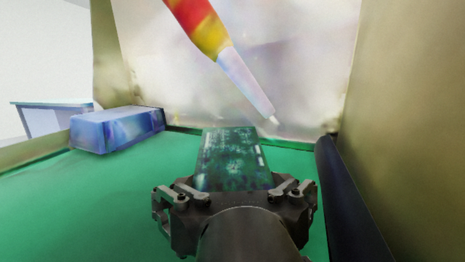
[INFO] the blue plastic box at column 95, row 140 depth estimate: 36 cm.
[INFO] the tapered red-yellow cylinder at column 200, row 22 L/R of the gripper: Left.
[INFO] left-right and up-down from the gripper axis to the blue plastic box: 29 cm left; 3 cm up.
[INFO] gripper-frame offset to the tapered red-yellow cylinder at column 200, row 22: 5 cm left; 23 cm up; 6 cm forward.
